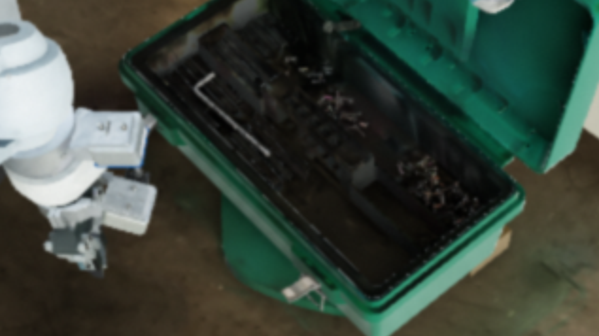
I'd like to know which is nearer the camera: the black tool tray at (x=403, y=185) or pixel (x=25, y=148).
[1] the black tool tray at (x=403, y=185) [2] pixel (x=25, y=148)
2
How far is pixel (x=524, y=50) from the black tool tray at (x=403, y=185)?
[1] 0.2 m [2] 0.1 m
1
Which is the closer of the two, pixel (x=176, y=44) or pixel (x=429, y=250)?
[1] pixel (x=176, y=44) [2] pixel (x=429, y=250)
2
